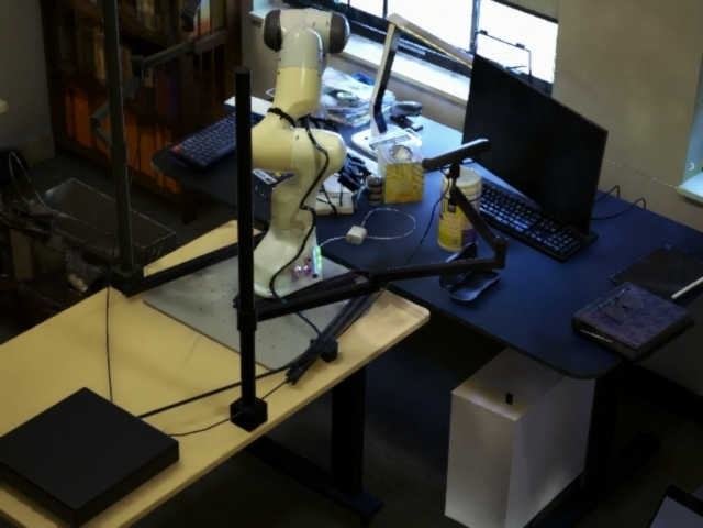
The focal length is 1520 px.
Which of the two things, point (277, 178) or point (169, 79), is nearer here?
point (277, 178)

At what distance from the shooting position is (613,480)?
4.38 metres

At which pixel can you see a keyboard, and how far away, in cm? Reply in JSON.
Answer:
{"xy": [220, 149], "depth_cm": 450.0}

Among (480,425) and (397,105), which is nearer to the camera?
(480,425)

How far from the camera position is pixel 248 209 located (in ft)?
10.19

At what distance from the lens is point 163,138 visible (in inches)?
218.81

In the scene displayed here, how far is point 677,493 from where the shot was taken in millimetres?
3505

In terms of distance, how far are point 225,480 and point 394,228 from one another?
0.89 meters

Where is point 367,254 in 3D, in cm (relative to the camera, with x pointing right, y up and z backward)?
(4.3, 2.5, -408.5)

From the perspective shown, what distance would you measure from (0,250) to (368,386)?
130.3 cm

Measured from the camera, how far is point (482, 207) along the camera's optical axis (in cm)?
424.5

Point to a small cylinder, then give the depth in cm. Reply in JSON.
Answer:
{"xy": [378, 179], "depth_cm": 427.1}

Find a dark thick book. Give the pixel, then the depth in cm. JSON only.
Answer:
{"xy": [640, 338], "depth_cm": 369.3}

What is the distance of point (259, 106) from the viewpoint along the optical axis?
4.77m

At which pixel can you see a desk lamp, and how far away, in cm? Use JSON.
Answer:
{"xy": [410, 28], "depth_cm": 438.7}

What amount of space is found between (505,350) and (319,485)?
2.103 feet

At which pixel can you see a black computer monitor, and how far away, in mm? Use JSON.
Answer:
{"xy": [529, 118], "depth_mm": 4092}

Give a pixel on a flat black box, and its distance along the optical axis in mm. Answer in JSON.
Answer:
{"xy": [55, 448], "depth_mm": 3233}

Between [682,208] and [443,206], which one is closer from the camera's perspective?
[443,206]

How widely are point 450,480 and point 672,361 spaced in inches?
34.81

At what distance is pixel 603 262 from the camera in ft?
13.38

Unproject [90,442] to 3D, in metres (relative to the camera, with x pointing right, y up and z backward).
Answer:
(-0.557, -0.381, -3.252)

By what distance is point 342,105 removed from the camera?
471.7 centimetres
